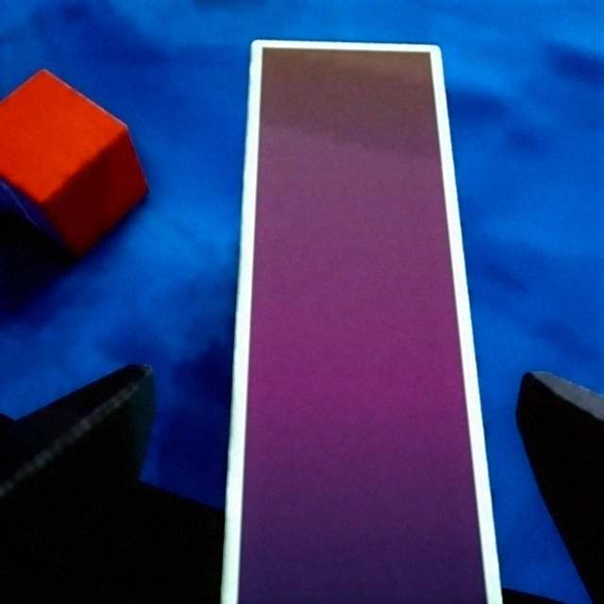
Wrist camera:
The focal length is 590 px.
How far is it from the rectangular box seen at column 376, row 187 over to the red cube seen at column 46, row 125?
Options: 144 millimeters | 37 millimeters | 91 millimeters | 58 millimeters
-> 91 millimeters
How far is it from the spot at pixel column 376, row 588 over to the spot at pixel column 111, row 561?
Options: 193 millimeters | 128 millimeters | 84 millimeters | 56 millimeters
-> 84 millimeters
How far is it from the spot at pixel column 499, row 163 over to the spot at pixel column 377, row 203?
Options: 47 millimeters | 99 millimeters
-> 99 millimeters
